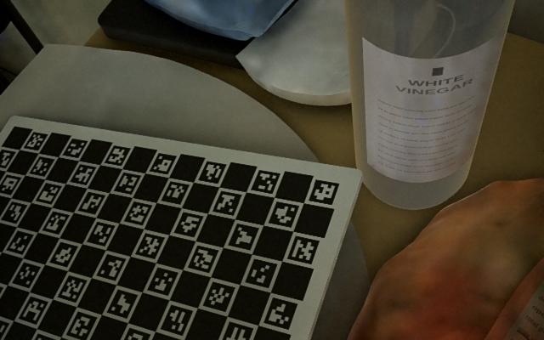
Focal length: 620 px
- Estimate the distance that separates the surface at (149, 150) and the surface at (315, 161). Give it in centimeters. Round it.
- roughly 12 cm
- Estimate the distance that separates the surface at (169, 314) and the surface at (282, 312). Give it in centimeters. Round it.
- roughly 7 cm
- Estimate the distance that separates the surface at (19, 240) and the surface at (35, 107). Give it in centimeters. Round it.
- roughly 13 cm
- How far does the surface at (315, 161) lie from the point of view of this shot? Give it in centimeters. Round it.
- roughly 45 cm
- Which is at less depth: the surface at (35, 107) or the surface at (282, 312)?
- the surface at (282, 312)
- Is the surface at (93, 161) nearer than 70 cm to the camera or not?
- yes
